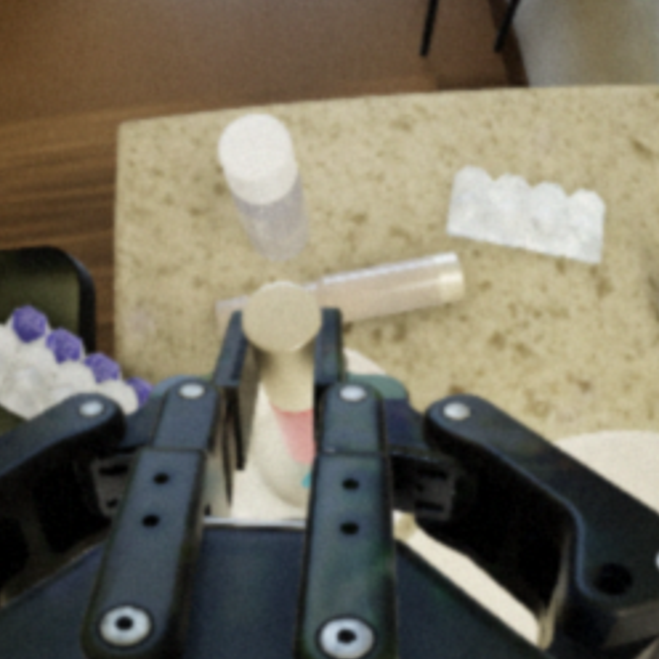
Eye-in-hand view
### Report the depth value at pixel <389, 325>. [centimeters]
Its depth is about 37.5 cm.

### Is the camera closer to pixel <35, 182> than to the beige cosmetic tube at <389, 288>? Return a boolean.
false

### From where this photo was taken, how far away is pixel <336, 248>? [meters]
Looks like 0.383 m.

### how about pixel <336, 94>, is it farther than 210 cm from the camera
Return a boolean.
false

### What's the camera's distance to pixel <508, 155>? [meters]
About 0.391 m from the camera.

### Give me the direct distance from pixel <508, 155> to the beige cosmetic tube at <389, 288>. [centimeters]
Close to 12.5 cm.

